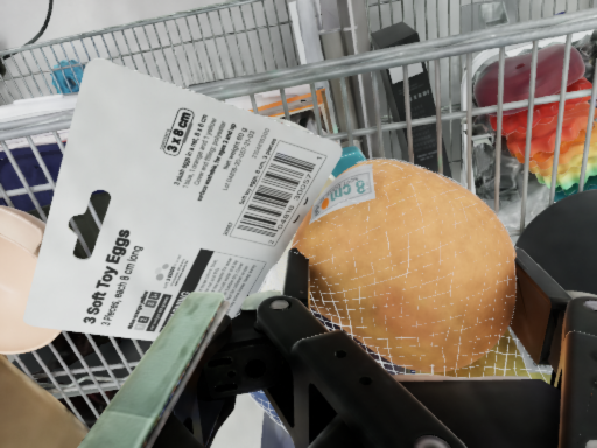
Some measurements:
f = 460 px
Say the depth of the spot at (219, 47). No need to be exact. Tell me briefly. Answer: It's 39 inches away.
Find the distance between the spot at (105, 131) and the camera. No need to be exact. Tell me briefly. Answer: I'd estimate 5 inches.
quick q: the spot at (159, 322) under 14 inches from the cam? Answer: yes
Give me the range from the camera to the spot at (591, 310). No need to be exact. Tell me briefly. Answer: I'd say 4 inches.
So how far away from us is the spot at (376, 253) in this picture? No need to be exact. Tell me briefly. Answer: Maybe 5 inches.
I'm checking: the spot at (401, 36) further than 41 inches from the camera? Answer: no
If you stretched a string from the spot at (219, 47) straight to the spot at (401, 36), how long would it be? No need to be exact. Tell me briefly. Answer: I get 17 inches.
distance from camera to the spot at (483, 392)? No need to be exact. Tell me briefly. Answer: Around 4 inches.
